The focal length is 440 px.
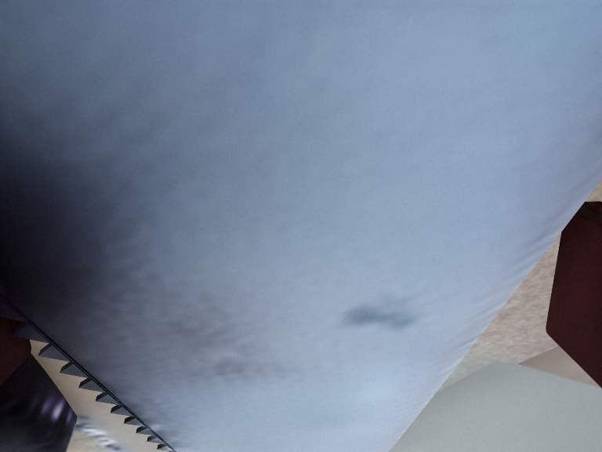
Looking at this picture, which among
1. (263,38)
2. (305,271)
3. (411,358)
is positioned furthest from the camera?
(411,358)

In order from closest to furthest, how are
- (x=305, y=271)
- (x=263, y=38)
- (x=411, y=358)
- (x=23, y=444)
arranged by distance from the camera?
(x=263, y=38) < (x=305, y=271) < (x=411, y=358) < (x=23, y=444)

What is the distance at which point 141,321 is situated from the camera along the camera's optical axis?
0.235 feet

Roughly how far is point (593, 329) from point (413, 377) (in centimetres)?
3.4

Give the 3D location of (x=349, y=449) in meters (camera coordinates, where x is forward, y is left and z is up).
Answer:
(0.123, -0.014, -0.062)

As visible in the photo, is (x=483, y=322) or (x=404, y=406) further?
(x=404, y=406)

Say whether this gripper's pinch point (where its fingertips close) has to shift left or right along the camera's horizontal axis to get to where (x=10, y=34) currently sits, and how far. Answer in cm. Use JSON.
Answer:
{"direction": "left", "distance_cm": 2.2}

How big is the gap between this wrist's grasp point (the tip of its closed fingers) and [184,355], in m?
0.02

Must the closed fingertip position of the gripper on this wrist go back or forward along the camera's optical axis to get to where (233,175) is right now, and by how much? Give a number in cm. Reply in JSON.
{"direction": "back", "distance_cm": 2.7}

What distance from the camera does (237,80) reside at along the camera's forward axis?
1.59 inches

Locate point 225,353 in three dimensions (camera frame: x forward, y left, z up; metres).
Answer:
(0.080, 0.014, -0.023)

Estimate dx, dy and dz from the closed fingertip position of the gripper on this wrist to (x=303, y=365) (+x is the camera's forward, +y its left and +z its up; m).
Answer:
(0.008, -0.003, -0.017)

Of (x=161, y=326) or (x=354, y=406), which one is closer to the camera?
(x=161, y=326)

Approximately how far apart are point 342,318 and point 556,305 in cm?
3.7

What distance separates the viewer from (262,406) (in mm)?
99

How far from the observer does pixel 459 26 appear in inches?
1.45

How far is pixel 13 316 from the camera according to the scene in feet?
0.23

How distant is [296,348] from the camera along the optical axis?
7.9cm

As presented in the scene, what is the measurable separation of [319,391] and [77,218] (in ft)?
0.20

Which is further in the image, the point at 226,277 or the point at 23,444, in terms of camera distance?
the point at 23,444

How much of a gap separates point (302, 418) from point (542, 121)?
0.284ft

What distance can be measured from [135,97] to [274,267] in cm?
2.9

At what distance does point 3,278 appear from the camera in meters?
0.06

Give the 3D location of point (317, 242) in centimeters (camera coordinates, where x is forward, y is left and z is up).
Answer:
(5.7, -0.2, -0.2)

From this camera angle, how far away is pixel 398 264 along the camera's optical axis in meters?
0.06

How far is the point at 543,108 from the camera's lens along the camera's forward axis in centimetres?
4.3
